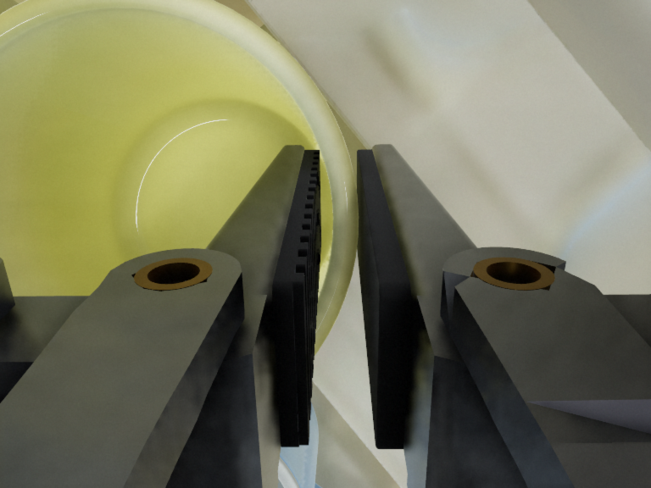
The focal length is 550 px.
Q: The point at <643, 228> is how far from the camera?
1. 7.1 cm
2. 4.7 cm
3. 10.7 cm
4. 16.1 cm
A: 4
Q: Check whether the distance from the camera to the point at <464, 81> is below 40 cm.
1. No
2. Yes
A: 2
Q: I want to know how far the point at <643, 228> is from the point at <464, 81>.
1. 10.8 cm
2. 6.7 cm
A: 2
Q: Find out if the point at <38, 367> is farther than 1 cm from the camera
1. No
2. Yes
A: 2
